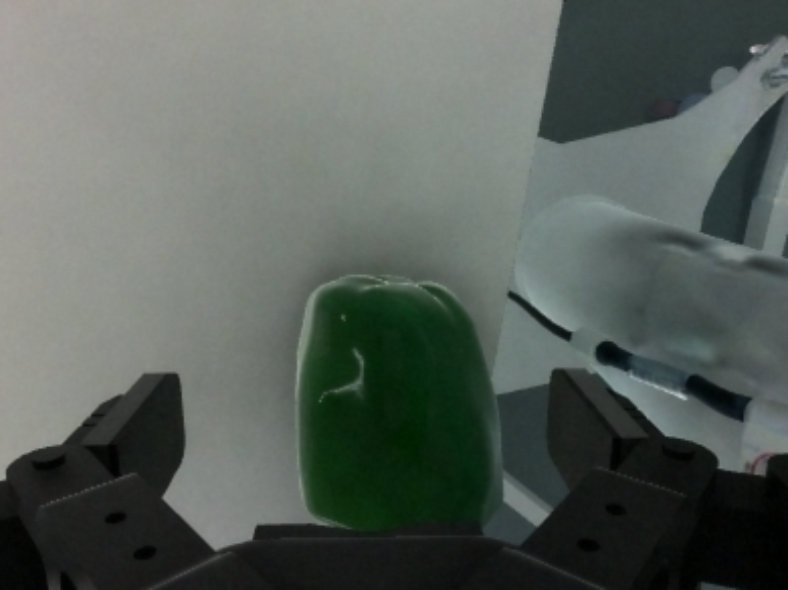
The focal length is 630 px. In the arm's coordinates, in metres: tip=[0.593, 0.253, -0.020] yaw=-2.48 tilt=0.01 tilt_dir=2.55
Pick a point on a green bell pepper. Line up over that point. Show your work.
Green bell pepper: pixel (362, 447)
Going straight down, the gripper lands at: (366, 342)
Gap right in the picture ≈ -0.002 m
Gap up in the picture ≈ -0.030 m
Picture right, in the arm's axes = (cos(yaw), sin(yaw)) = (cos(-2.48), sin(-2.48)) = (-0.789, -0.614)
Picture up, in the arm's axes = (-sin(yaw), cos(yaw)) = (0.614, -0.789)
Move = gap right × picture right + gap up × picture up = -0.002 × (-0.789, -0.614) + (-0.030) × (0.614, -0.789) = (-0.017, 0.025) m
New position = tip + move = (0.593, 0.253) + (-0.017, 0.025) = (0.576, 0.278) m
Distance to move = √((-0.017)² + 0.025²) = 0.030 m
Lined up to begin with (within 0.02 m)? 0.030 ≥ 0.02, so no
